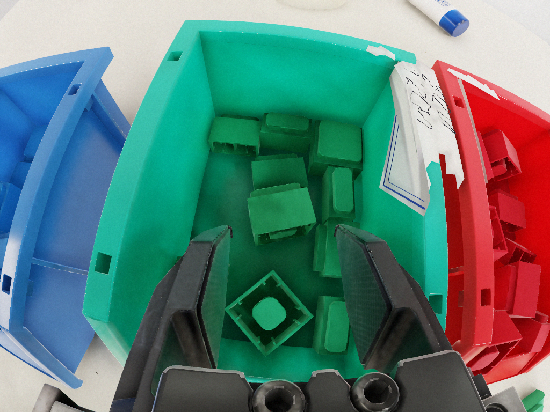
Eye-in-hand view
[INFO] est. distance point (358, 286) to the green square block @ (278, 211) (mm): 66
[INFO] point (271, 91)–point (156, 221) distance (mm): 96
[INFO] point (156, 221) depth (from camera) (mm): 104
